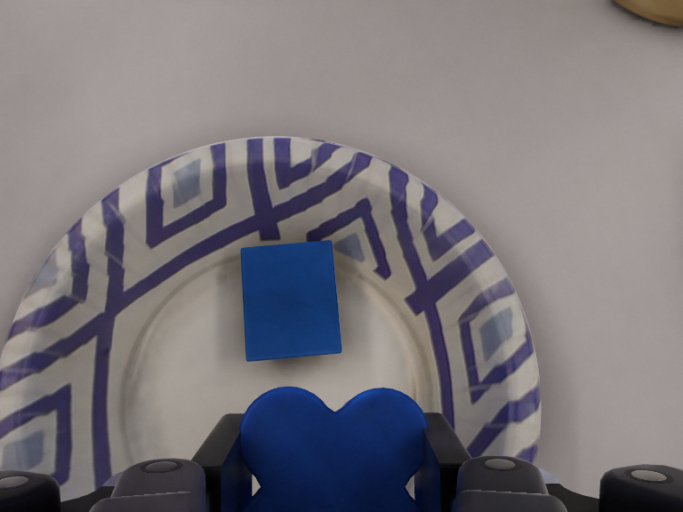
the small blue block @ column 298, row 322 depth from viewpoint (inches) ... 7.8
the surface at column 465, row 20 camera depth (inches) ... 9.8
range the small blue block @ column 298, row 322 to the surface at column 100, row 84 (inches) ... 4.8
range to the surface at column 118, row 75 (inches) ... 9.5
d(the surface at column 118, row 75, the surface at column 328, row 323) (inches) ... 5.0
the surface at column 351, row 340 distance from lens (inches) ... 8.5
